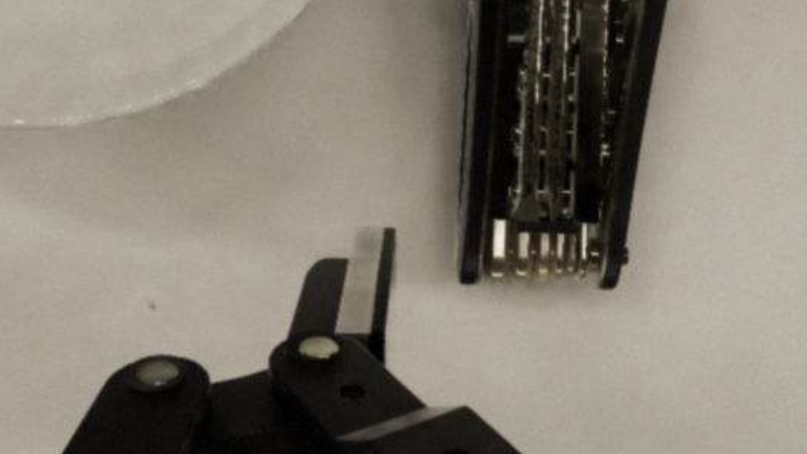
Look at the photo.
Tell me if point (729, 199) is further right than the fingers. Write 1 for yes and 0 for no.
1

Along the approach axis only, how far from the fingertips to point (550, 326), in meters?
About 0.089 meters along the axis.

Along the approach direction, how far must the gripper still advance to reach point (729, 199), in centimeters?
8.9 centimeters in the pointing direction.

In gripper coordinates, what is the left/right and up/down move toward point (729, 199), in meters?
It's 0.051 meters right and 0.023 meters down in the gripper's frame.

